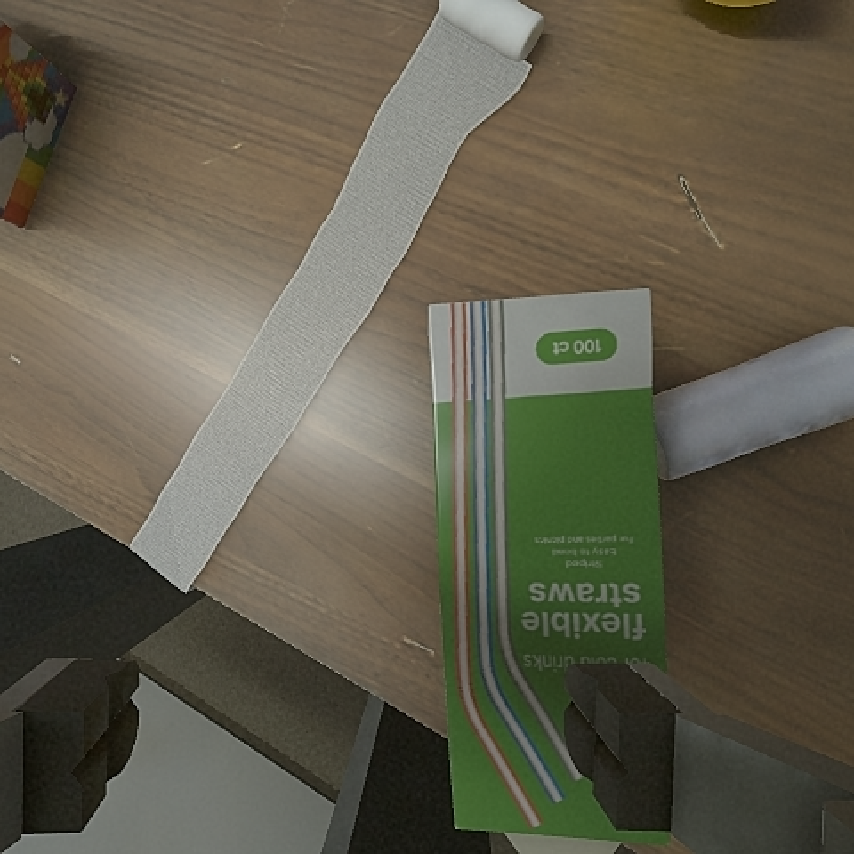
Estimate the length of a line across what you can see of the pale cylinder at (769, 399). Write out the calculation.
True span ≈ 3.4 cm
Edges: (755, 357), (784, 441)
Span in the image = √((784 − 755)² + (441 − 357)²) = 89 px
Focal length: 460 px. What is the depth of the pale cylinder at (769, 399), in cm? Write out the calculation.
Distance = focal length × true span ÷ span in the image = 460 × 3.4 ÷ 89 = 17.6 cm
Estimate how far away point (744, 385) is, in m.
0.180
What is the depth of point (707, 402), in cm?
18.1
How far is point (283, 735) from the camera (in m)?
1.171
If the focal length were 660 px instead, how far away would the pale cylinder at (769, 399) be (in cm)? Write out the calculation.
Distance = focal length × true span ÷ span in the image = 660 × 3.4 ÷ 89 = 25.2 cm
